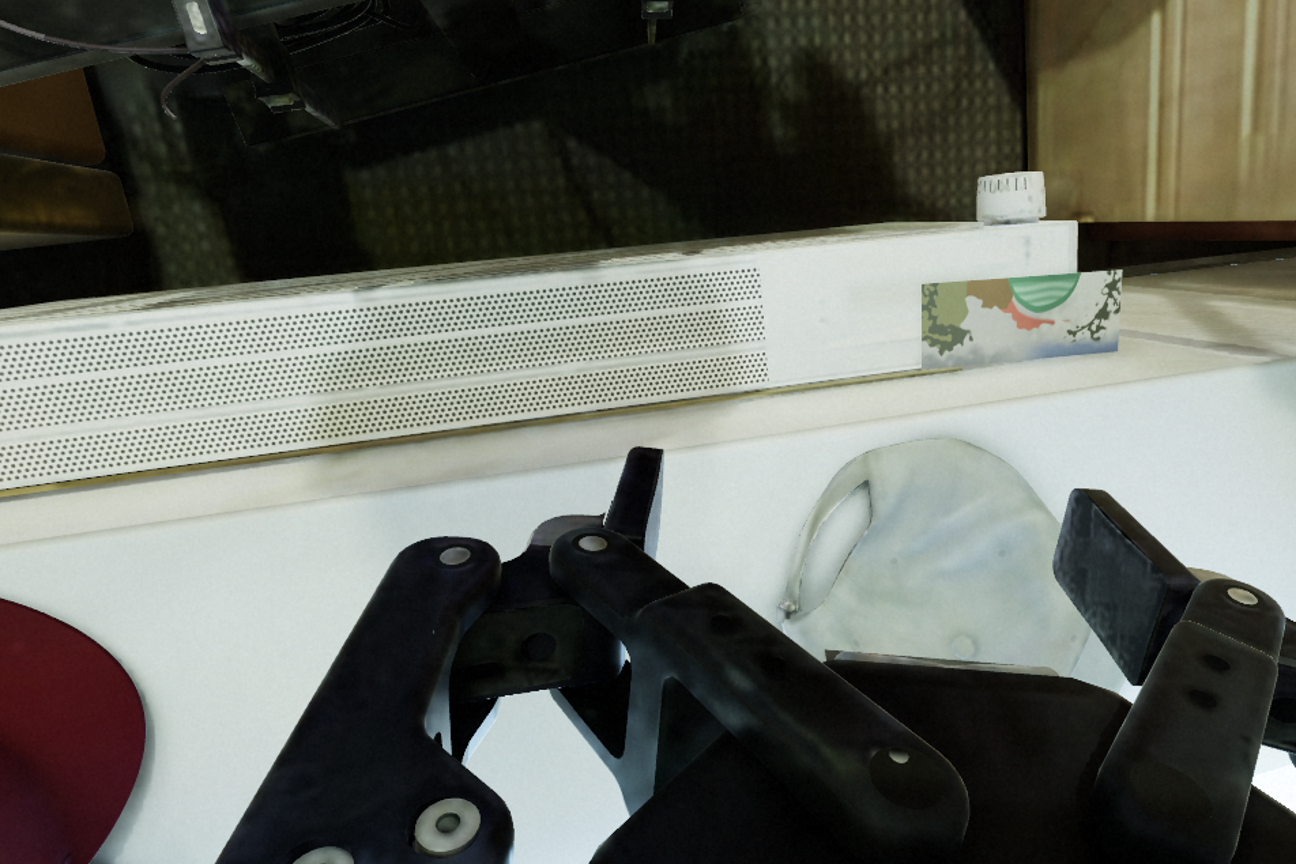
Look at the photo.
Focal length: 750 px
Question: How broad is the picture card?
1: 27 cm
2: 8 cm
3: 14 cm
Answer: 2

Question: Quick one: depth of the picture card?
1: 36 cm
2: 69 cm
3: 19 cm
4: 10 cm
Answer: 2

